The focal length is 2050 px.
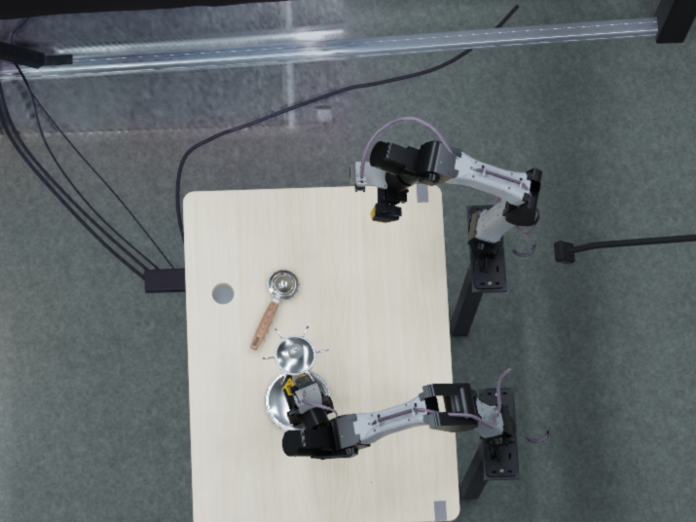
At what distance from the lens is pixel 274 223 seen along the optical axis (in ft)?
15.697

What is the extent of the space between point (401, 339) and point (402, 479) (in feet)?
1.069

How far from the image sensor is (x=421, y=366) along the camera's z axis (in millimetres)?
4697

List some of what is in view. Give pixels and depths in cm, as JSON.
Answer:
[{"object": "wooden handled utensil", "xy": [285, 280], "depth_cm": 471.9}]

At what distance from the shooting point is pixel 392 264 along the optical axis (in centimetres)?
476.5

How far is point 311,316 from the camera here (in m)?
4.723

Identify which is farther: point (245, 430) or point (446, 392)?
point (245, 430)

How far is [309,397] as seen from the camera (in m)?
4.403

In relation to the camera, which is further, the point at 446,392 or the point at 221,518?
the point at 221,518

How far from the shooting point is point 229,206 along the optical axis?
4.793 m

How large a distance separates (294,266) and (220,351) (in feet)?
0.866

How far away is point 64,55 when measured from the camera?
18.316ft

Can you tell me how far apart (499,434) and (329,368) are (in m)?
0.443

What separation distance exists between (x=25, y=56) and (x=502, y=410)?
5.924 ft

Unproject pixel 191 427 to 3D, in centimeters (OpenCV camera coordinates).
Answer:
(-35.5, 37.6, 464.0)

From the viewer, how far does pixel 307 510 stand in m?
4.594

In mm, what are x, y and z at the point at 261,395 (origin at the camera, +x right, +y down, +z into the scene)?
(-197, 307, 4666)
